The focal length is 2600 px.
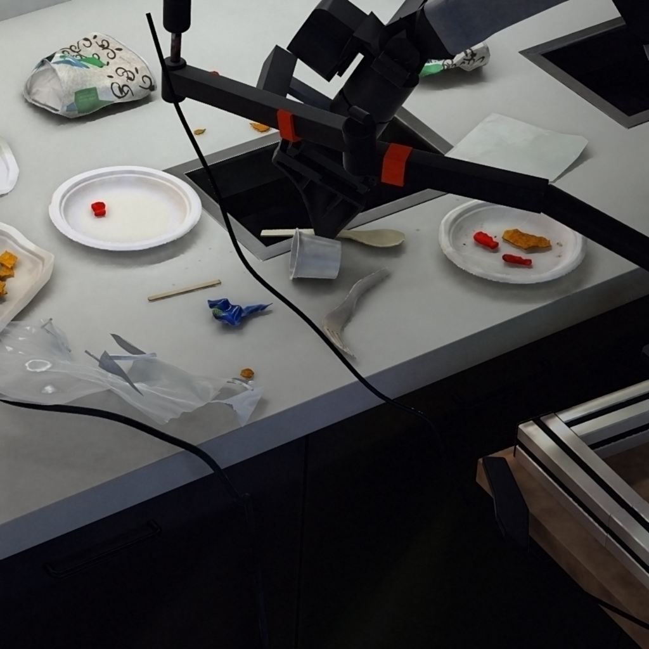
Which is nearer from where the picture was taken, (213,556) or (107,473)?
(107,473)

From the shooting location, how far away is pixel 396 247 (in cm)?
258.6

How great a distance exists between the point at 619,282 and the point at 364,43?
0.363m

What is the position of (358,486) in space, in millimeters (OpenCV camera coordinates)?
(33, 158, 2530)

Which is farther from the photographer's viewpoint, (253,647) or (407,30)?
(253,647)

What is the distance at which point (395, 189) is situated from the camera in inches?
125.11

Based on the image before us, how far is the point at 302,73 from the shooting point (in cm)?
284.3

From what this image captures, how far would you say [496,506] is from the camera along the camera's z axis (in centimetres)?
233.0

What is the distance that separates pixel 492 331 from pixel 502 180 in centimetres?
42.1

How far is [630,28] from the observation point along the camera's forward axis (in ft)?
7.520

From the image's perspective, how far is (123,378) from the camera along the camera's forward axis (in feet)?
7.868

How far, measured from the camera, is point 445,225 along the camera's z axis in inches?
101.96

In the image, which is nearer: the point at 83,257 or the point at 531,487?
the point at 531,487

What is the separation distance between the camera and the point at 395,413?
2504 mm

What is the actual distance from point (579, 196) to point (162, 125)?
447 millimetres

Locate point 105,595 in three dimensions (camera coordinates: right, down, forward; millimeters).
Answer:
(-202, 250, 2392)

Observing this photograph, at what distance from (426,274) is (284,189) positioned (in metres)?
0.689
